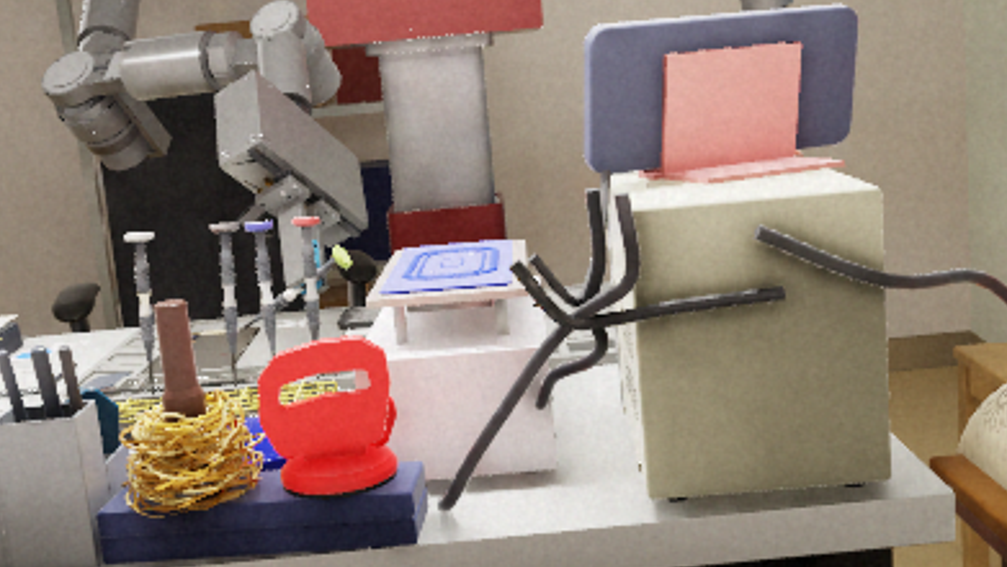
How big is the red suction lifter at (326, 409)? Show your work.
Real span ≈ 7.4 cm
Edges: (318, 340), (338, 497)
Apparent span = √((338 - 318)² + (497 - 340)²) = 158 px
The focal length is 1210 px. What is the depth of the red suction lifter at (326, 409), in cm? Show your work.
Distance from the camera = focal length · real span / apparent span = 1210 · 7.4 / 158 = 56.7 cm
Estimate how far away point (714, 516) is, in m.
0.576
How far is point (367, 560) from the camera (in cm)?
57.4
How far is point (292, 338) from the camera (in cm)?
105.2
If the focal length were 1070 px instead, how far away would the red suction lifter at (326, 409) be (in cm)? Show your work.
Distance from the camera = focal length · real span / apparent span = 1070 · 7.4 / 158 = 50.1 cm
